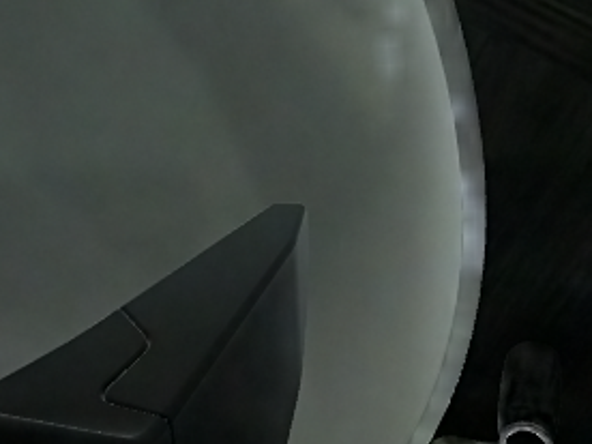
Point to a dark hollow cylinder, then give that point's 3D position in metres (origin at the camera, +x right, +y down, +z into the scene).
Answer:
(535, 421), at (0.276, 0.230, 1.016)

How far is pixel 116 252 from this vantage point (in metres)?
0.203

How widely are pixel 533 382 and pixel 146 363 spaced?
1.060m

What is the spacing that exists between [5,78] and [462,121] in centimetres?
12.5

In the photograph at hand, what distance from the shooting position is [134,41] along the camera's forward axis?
18.0cm

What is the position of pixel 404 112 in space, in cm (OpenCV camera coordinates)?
(1.8, -1.8, 15.0)

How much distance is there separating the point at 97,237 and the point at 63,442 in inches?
6.41

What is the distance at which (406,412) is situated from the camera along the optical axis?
0.125m

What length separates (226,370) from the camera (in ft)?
0.231

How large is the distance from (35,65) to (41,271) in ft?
0.153

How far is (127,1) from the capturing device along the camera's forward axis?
176 millimetres

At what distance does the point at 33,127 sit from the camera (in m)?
0.196

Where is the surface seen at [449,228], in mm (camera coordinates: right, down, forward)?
(21, 1, 123)

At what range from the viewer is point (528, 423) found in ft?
3.321

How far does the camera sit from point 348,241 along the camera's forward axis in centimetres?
17.0
